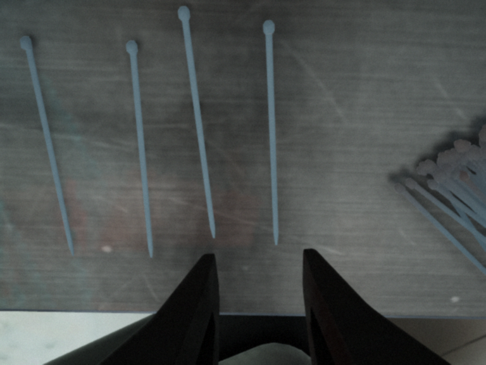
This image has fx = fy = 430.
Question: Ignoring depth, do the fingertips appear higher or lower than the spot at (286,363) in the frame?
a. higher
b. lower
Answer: a

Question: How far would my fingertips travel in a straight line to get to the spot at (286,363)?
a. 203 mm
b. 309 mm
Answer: a

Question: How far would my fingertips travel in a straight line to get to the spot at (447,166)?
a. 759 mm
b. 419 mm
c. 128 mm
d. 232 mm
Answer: c

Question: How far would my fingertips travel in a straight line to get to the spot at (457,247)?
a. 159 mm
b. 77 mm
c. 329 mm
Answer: a

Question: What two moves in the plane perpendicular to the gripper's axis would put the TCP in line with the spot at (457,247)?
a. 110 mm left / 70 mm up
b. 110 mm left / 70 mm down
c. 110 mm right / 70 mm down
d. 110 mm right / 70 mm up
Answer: c

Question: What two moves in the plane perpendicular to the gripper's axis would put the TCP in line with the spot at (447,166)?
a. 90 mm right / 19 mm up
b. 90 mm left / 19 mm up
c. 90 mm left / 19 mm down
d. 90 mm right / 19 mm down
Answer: d

